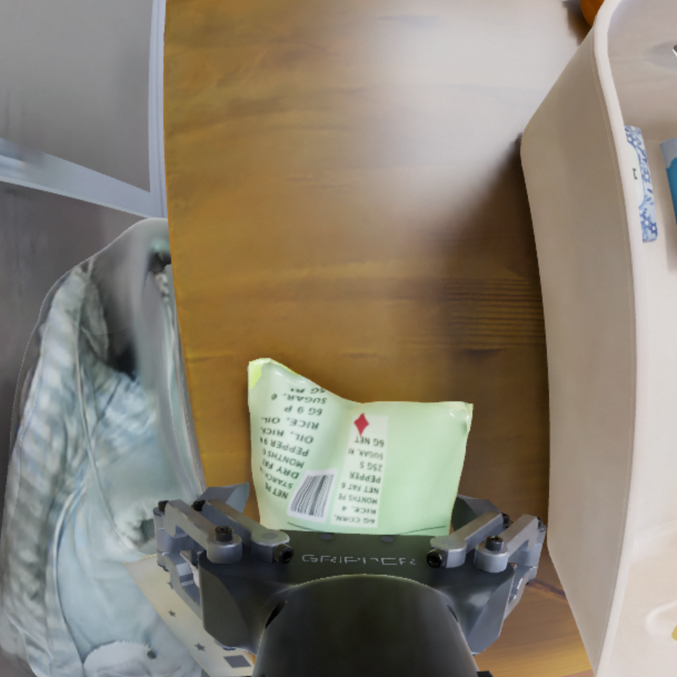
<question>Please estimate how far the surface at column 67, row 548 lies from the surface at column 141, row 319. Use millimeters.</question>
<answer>225 mm</answer>
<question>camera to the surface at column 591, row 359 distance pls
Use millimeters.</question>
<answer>139 mm</answer>
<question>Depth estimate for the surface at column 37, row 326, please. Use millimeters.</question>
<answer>376 mm</answer>
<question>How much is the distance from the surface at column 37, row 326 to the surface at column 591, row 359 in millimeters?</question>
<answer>470 mm</answer>
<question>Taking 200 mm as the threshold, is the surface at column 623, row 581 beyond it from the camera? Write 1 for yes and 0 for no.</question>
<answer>0</answer>
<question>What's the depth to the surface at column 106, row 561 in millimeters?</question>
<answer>309 mm</answer>
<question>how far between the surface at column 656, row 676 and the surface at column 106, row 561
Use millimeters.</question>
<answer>416 mm</answer>
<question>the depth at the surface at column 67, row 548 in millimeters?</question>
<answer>307 mm</answer>
